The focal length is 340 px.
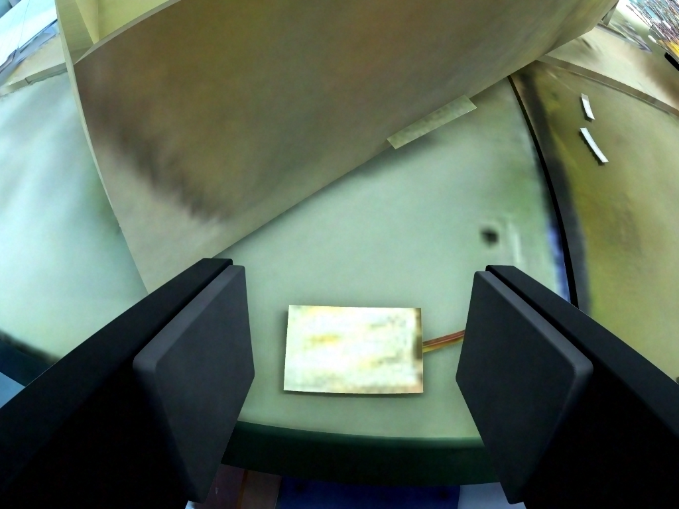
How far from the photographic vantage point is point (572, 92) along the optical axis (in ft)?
0.43

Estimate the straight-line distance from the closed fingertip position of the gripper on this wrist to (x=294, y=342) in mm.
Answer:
25

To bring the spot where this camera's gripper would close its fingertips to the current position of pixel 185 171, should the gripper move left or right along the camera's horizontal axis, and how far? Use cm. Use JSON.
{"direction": "left", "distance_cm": 3.3}

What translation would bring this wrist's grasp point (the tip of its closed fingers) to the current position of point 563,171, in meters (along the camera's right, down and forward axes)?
(0.085, -0.048, 0.042)

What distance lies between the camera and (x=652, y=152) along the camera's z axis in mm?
119

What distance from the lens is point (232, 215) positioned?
8.3cm

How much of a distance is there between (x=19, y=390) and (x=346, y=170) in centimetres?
134.1

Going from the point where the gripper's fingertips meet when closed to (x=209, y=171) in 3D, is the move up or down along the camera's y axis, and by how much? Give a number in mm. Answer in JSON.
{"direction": "up", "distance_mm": 32}

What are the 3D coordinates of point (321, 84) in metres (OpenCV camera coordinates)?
(-0.003, -0.032, 0.059)

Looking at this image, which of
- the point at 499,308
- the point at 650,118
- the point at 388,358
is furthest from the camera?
the point at 650,118

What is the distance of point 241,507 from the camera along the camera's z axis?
342 millimetres

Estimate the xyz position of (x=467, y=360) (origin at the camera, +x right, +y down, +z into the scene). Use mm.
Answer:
(27, 22, 65)

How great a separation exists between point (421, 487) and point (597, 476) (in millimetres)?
823

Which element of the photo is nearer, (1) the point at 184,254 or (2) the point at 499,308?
(2) the point at 499,308

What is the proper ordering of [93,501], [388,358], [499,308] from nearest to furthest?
[93,501] < [499,308] < [388,358]

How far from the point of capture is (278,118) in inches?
2.40

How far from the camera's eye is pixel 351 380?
0.08 m

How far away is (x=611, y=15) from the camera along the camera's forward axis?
15.3 centimetres

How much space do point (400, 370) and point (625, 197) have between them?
0.12m

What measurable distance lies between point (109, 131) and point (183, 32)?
0.02m

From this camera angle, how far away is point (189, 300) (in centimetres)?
4.6

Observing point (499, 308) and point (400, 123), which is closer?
point (499, 308)

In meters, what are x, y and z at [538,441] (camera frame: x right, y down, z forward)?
(0.026, 0.025, 0.034)

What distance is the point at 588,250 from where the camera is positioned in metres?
0.10

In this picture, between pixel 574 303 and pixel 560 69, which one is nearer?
pixel 574 303

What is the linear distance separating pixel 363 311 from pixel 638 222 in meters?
0.12
